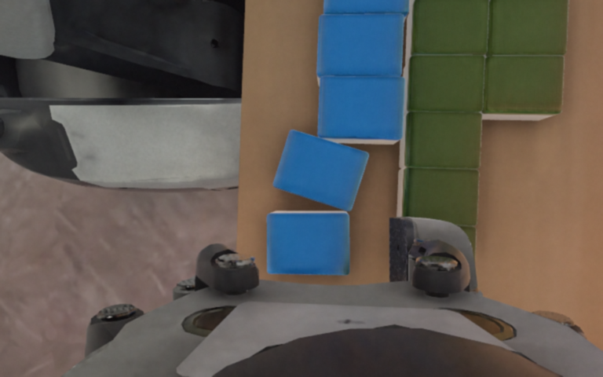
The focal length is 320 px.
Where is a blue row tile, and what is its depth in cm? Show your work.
Position in the image: (308, 240)
Edges: (266, 242), (349, 243)
Apparent size = sqrt((349 - 266)**2 + (243 - 242)**2) = 83 px
Physical size ~ 4.2 cm
Depth = focal length * physical size / apparent size = 320 * 4.2 / 83 = 16.2 cm
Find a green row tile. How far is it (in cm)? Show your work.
Position in the image: (528, 94)
Edges: (522, 55), (522, 120)
Apparent size = 120 - 55 = 65 px
Physical size ~ 3.2 cm
Depth = focal length * physical size / apparent size = 320 * 3.2 / 65 = 15.8 cm
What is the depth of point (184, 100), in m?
0.58
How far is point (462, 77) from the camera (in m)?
0.16
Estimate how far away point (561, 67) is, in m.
0.16
